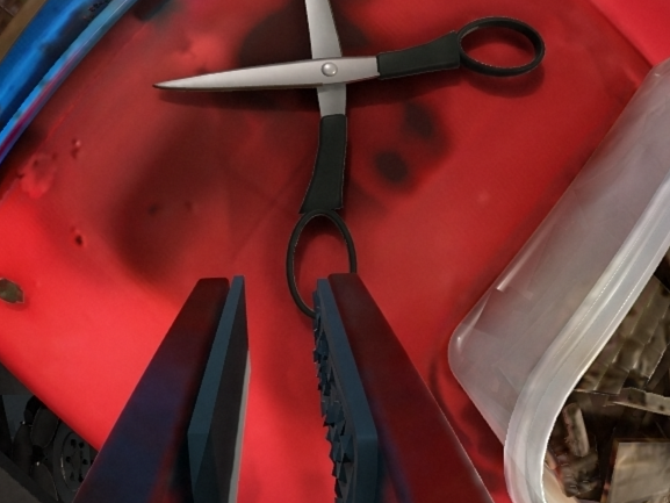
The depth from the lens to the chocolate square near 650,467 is 5 inches.
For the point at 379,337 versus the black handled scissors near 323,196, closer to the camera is the point at 379,337.
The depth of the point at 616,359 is 5 inches.
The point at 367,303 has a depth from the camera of 3 inches.
